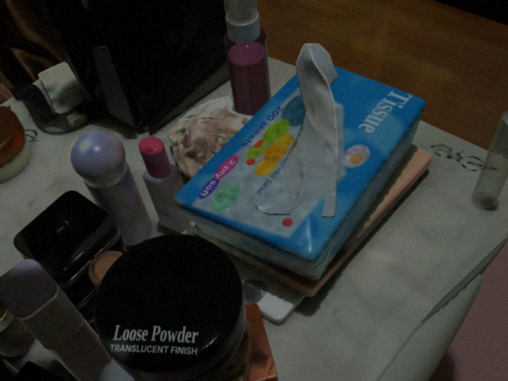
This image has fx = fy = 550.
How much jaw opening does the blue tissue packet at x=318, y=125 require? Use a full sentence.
Edge to edge, the blue tissue packet at x=318, y=125 spans 4.6 in.
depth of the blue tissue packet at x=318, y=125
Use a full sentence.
The depth of the blue tissue packet at x=318, y=125 is 15.6 in.
